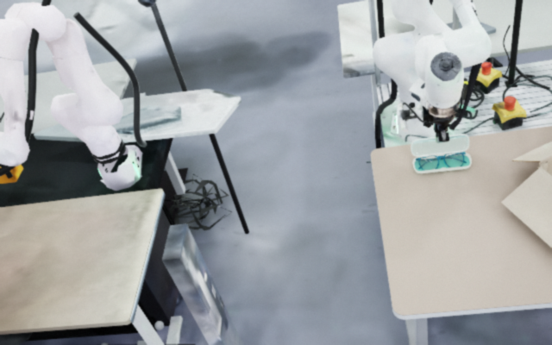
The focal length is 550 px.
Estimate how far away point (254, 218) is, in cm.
285.4
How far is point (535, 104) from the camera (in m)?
1.95
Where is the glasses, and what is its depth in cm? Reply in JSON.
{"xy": [450, 161], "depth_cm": 160.3}
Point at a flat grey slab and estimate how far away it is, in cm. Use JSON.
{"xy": [148, 122], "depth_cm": 208.4}
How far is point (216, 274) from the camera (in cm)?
264.0
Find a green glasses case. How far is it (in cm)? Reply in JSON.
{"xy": [458, 140], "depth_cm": 161.9}
